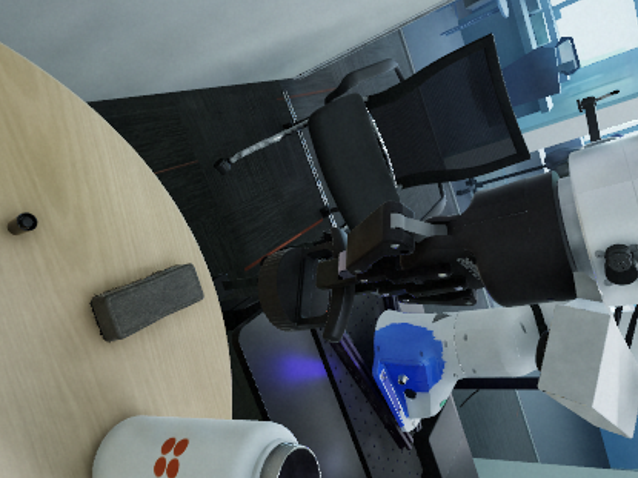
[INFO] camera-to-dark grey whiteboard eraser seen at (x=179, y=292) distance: 0.538 metres.
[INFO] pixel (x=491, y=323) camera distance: 0.715 metres.
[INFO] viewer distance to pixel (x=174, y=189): 1.463 metres.
